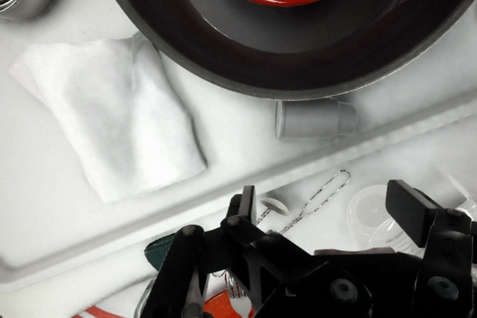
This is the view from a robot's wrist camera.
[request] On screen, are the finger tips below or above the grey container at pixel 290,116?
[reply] below
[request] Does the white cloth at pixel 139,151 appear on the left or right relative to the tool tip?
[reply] left
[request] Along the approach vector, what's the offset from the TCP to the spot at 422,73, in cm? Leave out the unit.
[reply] 10.9
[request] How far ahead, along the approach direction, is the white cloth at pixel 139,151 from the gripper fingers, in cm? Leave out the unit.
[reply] 7.3
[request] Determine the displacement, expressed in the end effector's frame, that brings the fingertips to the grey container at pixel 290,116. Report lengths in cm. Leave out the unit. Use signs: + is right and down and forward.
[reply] [-1.2, -3.7, 6.4]
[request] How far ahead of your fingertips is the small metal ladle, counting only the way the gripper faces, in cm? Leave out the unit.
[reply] 7.3
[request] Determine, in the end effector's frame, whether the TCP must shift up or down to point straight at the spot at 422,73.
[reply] up
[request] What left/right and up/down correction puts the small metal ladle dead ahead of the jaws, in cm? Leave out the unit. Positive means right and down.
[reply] [-2.3, 5.3]
